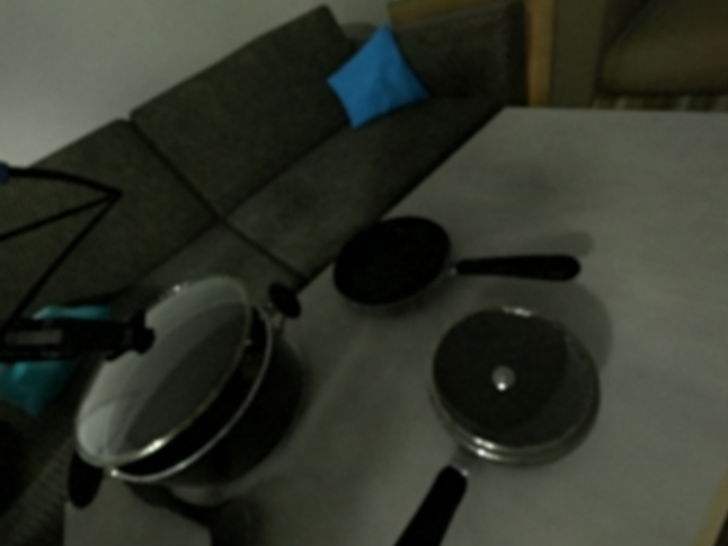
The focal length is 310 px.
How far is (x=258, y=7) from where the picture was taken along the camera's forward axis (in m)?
1.137

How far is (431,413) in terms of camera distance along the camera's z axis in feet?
1.144

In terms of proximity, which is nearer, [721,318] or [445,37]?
[721,318]

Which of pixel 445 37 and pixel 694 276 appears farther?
pixel 445 37

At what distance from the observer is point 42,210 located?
0.832 meters

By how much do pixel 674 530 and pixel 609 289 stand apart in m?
0.239

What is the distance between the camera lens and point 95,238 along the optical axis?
2.899 feet

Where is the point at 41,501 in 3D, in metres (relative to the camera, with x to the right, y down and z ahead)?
(-0.538, 0.384, 0.533)

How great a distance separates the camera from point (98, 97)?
96.9 cm

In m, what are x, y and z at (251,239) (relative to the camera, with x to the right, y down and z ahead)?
(-0.313, -0.093, 0.889)

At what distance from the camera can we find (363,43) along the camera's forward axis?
117.3cm

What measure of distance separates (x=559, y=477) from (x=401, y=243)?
1.302 ft

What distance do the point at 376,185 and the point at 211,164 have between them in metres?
0.559

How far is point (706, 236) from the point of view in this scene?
0.362m

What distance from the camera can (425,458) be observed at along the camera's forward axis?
32.0cm

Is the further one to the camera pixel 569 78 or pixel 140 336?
pixel 569 78

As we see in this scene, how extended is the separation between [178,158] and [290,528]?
1009mm
